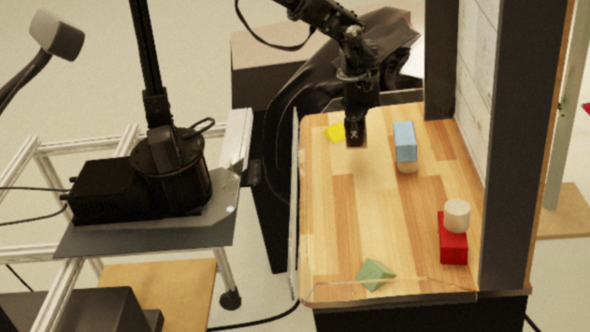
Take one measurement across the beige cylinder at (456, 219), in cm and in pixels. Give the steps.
True span ≈ 4.0 cm
Endpoints: (456, 232), (458, 198)
Span in the image = sqrt((458 - 456)^2 + (232 - 198)^2) = 34 px
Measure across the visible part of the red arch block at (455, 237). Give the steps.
True span ≈ 2.9 cm
Endpoints: (439, 239), (466, 237)
Span in the image = sqrt((466 - 439)^2 + (239 - 237)^2) = 27 px
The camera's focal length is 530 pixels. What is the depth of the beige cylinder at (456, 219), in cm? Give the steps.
Depth = focal length * true span / span in the image = 530 * 4.0 / 34 = 62.4 cm
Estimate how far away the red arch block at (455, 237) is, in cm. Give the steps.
Depth = focal length * true span / span in the image = 530 * 2.9 / 27 = 56.9 cm
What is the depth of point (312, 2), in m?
0.637
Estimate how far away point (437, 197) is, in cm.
71.4
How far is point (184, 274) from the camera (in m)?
1.188
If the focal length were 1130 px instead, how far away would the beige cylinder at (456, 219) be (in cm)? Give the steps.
Depth = focal length * true span / span in the image = 1130 * 4.0 / 34 = 132.9 cm
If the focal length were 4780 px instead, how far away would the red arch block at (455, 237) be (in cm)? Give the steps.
Depth = focal length * true span / span in the image = 4780 * 2.9 / 27 = 513.4 cm
